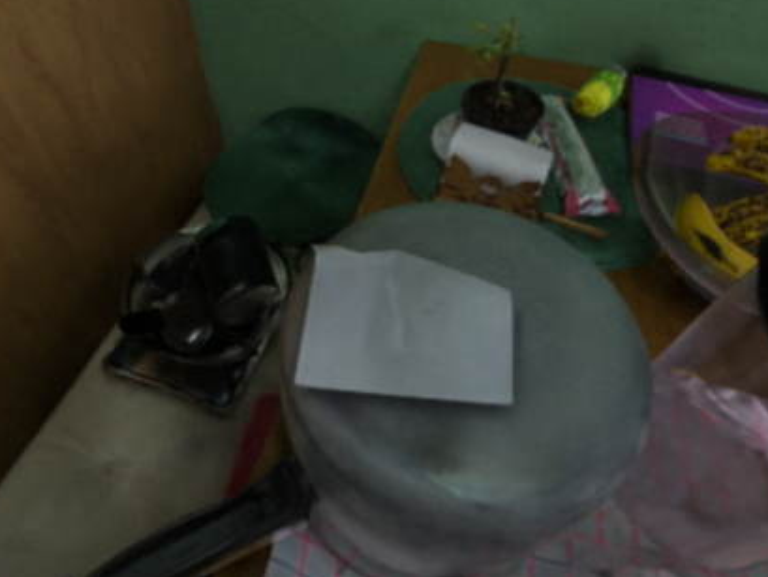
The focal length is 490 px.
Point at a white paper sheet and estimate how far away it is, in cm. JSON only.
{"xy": [408, 337], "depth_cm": 26.6}
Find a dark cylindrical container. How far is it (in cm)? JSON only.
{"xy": [233, 256], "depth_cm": 68.9}
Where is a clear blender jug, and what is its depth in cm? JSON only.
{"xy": [740, 467], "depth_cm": 27.1}
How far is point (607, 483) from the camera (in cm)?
24.2
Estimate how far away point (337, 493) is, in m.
0.261
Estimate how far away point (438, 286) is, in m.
0.275
